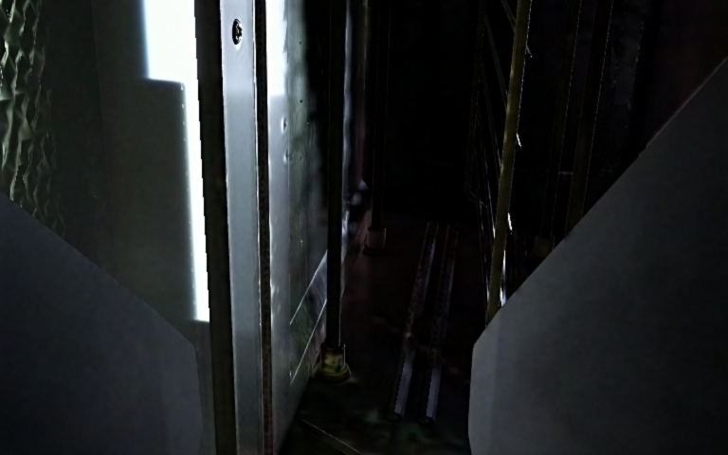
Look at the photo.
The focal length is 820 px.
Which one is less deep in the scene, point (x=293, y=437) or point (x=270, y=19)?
Pretty sure it's point (x=270, y=19).

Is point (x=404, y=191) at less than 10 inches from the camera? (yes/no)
no

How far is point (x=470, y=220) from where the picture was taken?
21.2 inches.

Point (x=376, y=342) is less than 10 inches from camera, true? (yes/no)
no

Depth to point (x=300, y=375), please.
That's 13.4 inches.

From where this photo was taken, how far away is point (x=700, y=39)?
Estimated at 15.1 inches.

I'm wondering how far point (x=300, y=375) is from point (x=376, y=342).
It's about 2.4 inches.

